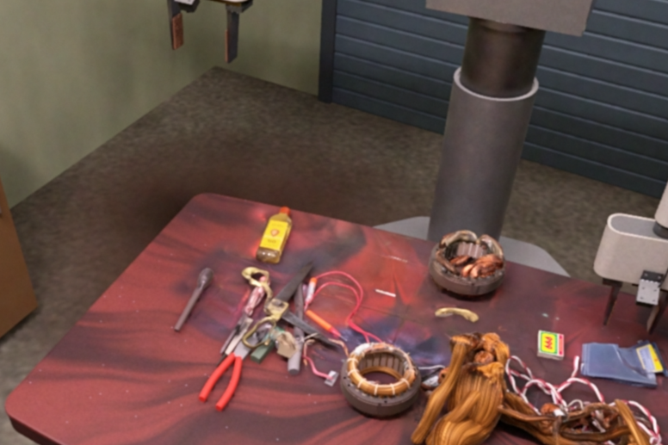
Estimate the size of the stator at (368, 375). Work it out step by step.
Actual span ≈ 12.0 cm
Edges: (342, 366), (419, 392)
Span in pixels = √((419 − 342)² + (392 − 366)²) = 81 px
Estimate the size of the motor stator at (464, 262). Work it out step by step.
Actual span ≈ 12.9 cm
Edges: (430, 255), (505, 272)
Span in pixels = √((505 − 430)² + (272 − 255)²) = 77 px
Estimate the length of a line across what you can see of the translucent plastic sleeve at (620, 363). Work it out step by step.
Actual span ≈ 12.8 cm
Edges: (582, 363), (664, 363)
Span in pixels = 664 − 582 = 82 px
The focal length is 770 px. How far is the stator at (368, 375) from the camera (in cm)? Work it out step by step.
Distance from the camera = focal length × actual span / span in pixels = 770 × 12.0 / 81 = 114.1 cm
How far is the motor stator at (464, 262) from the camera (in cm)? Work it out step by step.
Distance from the camera = focal length × actual span / span in pixels = 770 × 12.9 / 77 = 129.0 cm
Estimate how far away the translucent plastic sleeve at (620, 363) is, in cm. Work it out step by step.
Distance from the camera = focal length × actual span / span in pixels = 770 × 12.8 / 82 = 120.2 cm
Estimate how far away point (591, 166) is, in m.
2.848
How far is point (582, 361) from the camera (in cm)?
123.4
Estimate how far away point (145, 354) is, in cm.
123.6
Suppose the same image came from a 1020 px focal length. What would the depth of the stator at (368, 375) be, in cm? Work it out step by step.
Distance from the camera = focal length × actual span / span in pixels = 1020 × 12.0 / 81 = 151.1 cm
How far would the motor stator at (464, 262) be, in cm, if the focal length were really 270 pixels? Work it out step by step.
Distance from the camera = focal length × actual span / span in pixels = 270 × 12.9 / 77 = 45.2 cm
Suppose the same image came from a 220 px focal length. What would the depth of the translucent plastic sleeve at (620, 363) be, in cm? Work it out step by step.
Distance from the camera = focal length × actual span / span in pixels = 220 × 12.8 / 82 = 34.3 cm
